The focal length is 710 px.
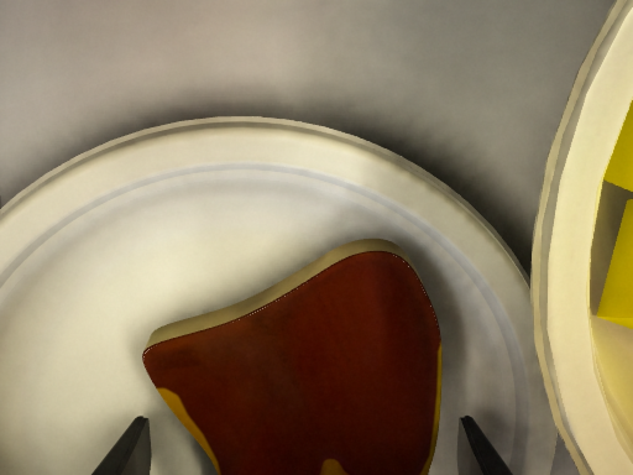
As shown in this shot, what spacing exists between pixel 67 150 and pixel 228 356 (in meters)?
0.06

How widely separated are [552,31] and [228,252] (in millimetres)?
89

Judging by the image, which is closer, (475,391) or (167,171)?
(167,171)

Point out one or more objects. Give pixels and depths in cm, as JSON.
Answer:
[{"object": "brown toy steak", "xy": [266, 390], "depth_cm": 16.0}]

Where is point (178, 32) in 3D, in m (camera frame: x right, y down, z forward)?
(-0.030, -0.044, 0.154)

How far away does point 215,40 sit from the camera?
155 mm

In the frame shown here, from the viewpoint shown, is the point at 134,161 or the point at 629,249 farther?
the point at 629,249

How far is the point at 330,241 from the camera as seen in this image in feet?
0.54

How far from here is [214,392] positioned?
160 millimetres

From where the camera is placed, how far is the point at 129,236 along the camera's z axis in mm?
159

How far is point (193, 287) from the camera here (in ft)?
0.54

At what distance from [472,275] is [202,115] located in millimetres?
70

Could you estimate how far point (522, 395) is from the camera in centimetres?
16.7

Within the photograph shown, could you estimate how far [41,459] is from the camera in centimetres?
17.2

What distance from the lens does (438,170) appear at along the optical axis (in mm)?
168

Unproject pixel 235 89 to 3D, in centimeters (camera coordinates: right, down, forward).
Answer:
(-1.8, -3.3, 15.8)

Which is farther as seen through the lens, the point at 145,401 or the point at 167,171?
the point at 145,401

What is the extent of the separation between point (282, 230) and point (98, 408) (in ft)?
0.20
